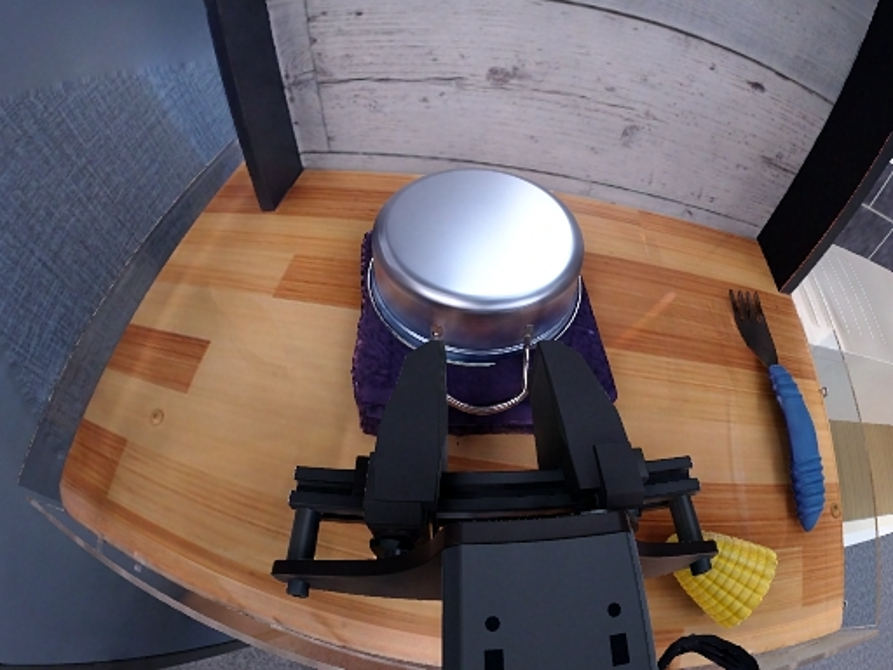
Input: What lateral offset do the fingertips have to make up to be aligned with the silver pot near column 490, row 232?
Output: 4mm right
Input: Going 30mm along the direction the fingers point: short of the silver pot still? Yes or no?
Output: yes
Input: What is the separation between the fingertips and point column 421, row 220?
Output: 70mm
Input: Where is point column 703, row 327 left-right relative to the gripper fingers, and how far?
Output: 118mm right
